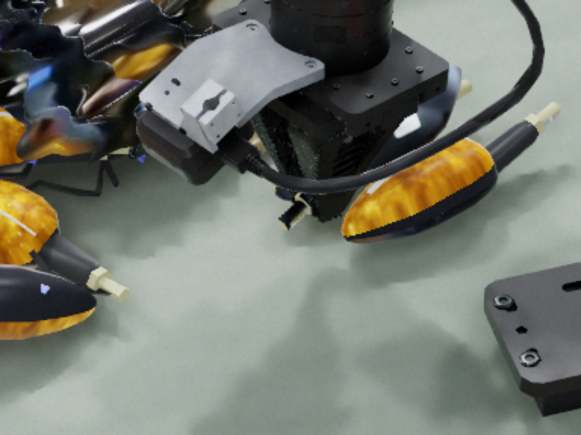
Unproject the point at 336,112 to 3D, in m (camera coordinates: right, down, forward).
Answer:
(0.021, -0.048, 1.085)

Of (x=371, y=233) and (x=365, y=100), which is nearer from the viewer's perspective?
(x=365, y=100)

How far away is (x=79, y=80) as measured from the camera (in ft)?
3.982

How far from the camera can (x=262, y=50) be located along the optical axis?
109.9cm

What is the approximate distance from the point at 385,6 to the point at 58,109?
0.652 ft

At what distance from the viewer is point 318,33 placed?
1086mm

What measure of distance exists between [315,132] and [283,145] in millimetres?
54

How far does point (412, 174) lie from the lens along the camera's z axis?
1.190 m

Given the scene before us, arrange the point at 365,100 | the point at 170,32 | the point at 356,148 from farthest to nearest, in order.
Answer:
the point at 170,32 > the point at 356,148 > the point at 365,100

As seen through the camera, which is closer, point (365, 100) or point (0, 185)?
point (365, 100)

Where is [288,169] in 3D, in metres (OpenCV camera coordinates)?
(-0.001, -0.023, 1.166)

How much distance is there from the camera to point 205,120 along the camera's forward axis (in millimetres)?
1045

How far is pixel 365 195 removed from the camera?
1195mm

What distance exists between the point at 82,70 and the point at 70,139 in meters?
0.041

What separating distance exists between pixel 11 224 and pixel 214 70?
156 mm

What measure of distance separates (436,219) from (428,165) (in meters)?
0.027

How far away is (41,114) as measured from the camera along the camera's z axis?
3.932 ft

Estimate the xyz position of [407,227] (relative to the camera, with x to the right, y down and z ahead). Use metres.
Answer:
(0.058, 0.005, 1.186)

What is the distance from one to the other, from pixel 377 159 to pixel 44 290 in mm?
177

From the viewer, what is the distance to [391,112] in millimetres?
1098

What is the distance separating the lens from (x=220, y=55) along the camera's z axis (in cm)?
109.5

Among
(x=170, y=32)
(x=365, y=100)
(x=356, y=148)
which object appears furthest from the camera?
(x=170, y=32)

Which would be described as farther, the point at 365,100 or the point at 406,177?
the point at 406,177
